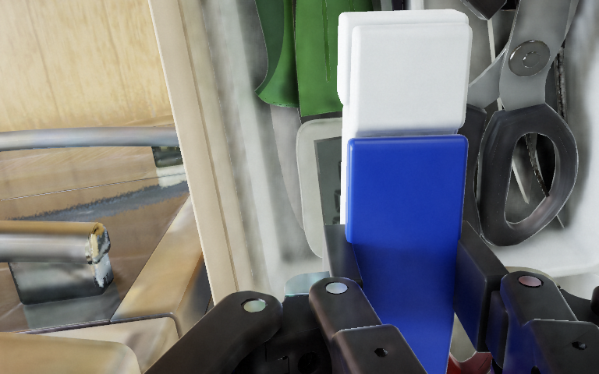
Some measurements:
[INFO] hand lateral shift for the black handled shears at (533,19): right 83 millimeters
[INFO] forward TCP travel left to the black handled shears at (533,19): 109 millimeters
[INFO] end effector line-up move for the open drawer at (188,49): left 70 millimeters; up 55 millimeters
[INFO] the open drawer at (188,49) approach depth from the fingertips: 76 millimeters
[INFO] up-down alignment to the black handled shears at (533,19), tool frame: up 65 millimeters
